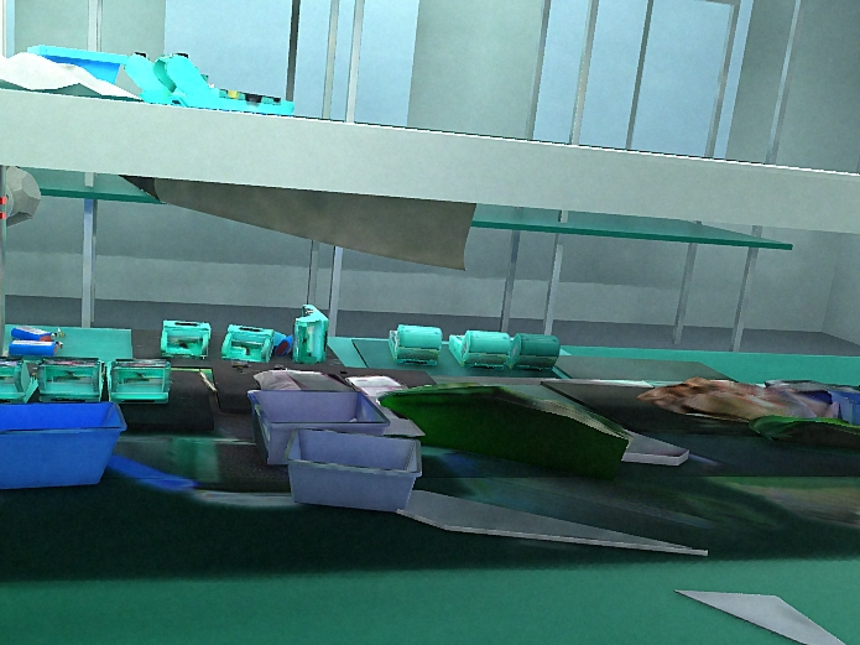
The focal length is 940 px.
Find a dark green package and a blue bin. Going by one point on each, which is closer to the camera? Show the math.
Dark green package: pixel (561, 445), depth ~ 119.1 cm
Blue bin: pixel (35, 432), depth ~ 97.4 cm
Compare the depths: 97.4 < 119.1
Closer to the camera: blue bin
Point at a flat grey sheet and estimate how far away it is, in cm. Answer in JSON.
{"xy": [494, 524], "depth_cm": 100.1}
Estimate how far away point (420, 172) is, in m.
0.713
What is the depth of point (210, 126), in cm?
66.6
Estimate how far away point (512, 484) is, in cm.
113.7
